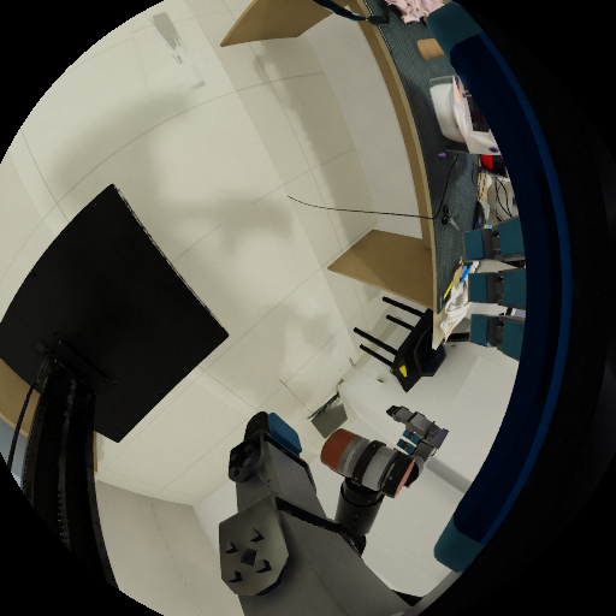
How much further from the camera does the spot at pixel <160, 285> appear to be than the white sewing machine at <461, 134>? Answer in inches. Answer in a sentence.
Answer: My estimate is 6.5 inches.
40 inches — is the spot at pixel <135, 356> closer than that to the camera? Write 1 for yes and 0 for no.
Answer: 1
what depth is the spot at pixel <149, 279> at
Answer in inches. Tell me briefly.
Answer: Somewhere near 18.1 inches.
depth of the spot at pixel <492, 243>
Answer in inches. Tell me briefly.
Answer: Maybe 5.3 inches.
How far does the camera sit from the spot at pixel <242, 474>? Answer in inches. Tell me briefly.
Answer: Estimated at 2.7 inches.
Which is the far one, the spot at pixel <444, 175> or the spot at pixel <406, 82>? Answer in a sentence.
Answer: That's the spot at pixel <444, 175>.
